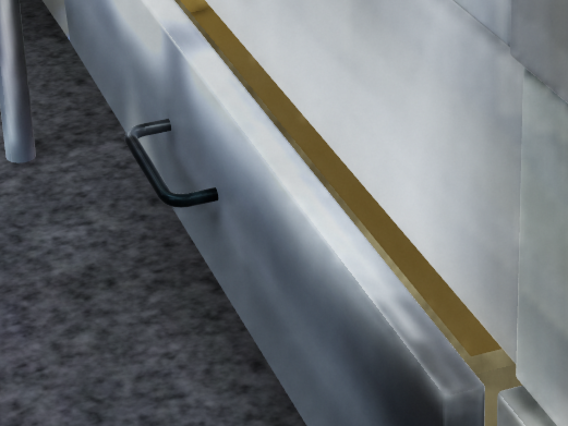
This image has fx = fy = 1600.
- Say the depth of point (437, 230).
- 0.708 metres.
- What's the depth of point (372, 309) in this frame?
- 0.712 metres.
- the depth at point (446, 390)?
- 0.649 metres.
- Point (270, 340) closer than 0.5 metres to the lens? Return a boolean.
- False
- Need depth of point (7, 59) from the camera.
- 1.366 metres.
